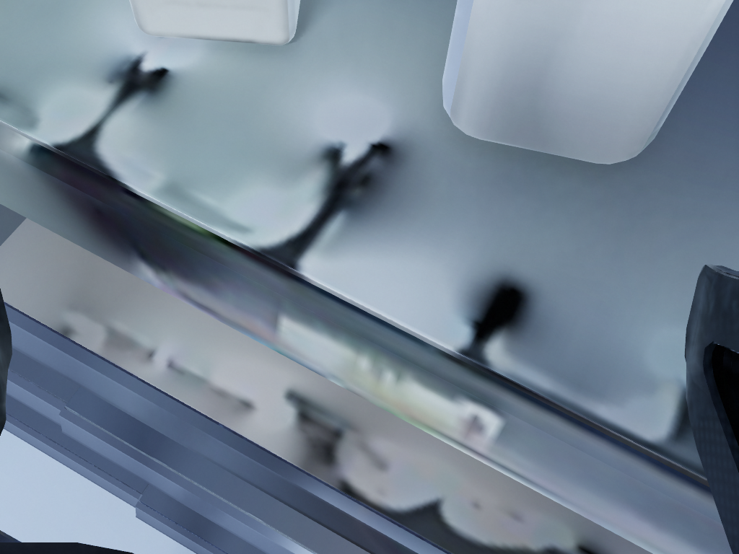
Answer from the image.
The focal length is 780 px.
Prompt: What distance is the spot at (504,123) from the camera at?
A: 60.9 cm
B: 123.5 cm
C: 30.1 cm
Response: C

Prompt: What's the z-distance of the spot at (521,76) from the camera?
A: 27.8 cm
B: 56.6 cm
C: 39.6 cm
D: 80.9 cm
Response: A

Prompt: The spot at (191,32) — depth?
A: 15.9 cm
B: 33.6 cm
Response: B

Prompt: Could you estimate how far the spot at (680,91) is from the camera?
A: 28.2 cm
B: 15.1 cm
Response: A

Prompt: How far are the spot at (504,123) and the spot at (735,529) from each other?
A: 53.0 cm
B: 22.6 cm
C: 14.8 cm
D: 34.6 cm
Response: B

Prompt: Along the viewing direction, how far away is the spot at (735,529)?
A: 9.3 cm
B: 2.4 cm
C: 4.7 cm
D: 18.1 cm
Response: A

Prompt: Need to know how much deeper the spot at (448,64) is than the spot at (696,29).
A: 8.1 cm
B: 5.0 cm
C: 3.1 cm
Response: B

